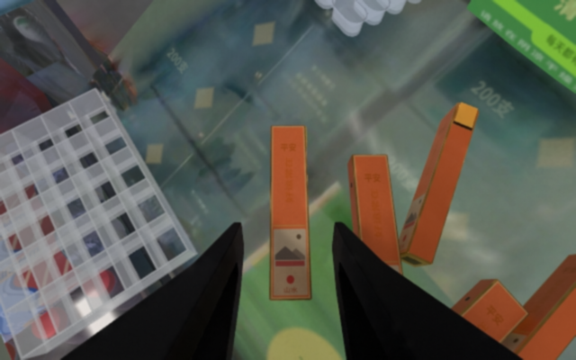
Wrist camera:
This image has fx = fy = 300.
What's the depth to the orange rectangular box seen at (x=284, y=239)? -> About 132 millimetres.
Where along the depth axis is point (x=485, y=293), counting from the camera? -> About 126 millimetres.
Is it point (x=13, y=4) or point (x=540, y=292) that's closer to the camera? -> Point (x=540, y=292).
